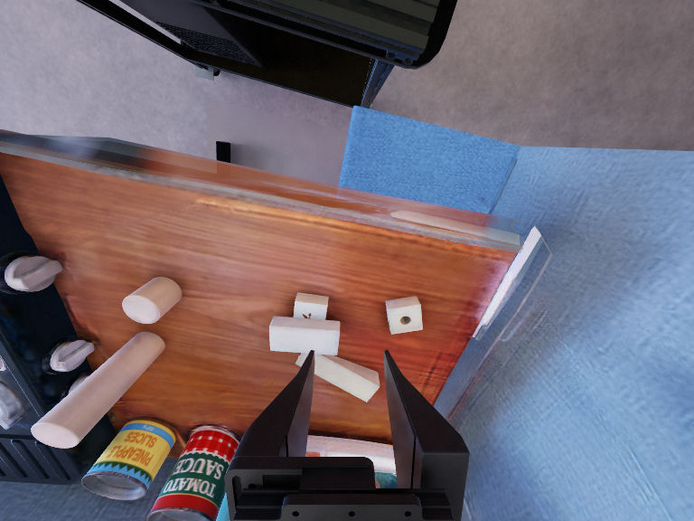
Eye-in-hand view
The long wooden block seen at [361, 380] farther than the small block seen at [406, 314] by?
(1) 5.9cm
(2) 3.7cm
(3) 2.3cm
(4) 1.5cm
2
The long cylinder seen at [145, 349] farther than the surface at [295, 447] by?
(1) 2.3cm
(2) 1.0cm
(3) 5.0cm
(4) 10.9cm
4
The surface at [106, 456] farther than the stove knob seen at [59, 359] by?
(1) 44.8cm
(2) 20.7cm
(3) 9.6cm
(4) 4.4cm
4
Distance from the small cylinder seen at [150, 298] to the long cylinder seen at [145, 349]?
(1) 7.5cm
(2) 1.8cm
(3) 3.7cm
1
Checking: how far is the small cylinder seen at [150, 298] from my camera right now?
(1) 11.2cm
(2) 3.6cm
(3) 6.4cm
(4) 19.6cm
4
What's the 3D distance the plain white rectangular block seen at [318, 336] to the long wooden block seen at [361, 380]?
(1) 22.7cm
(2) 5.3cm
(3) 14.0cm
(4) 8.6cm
4
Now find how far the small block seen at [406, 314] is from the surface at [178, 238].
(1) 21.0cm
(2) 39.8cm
1
